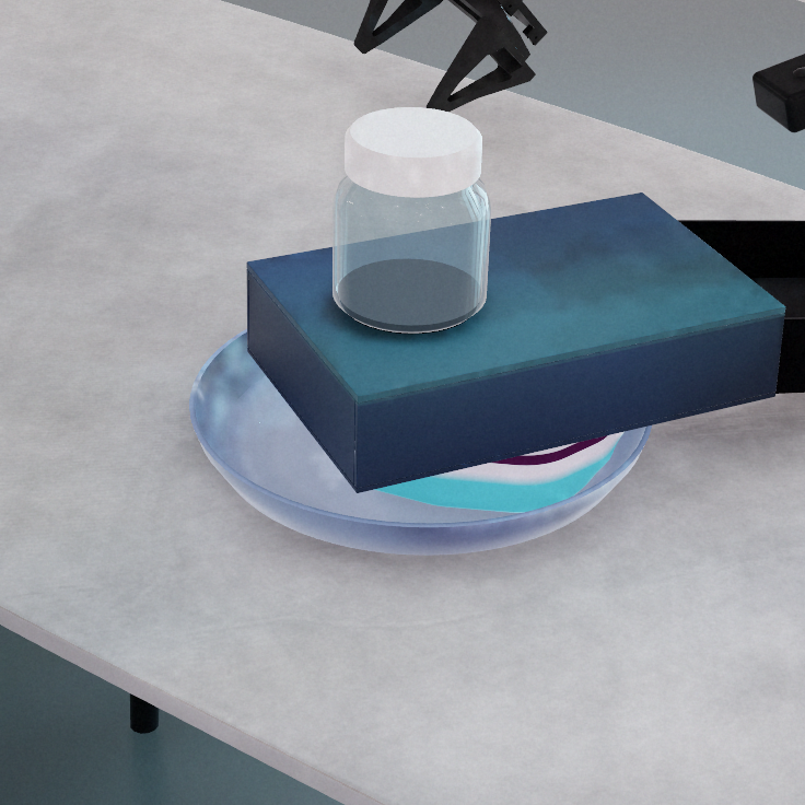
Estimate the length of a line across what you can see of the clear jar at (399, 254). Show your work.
Actual size ≈ 7.8 cm
Edge pixels: (332, 252), (488, 257)
Size in the image = √((488 − 332)² + (257 − 252)²) = 156 px
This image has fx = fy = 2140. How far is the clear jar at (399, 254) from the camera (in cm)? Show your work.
Distance from the camera = focal length × actual size ÷ size in the image = 2140 × 7.8 ÷ 156 = 107.0 cm
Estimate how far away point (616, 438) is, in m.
1.146
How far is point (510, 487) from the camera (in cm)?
110.9
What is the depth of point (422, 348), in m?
1.059
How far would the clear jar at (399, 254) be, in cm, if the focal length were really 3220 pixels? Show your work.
Distance from the camera = focal length × actual size ÷ size in the image = 3220 × 7.8 ÷ 156 = 161.0 cm
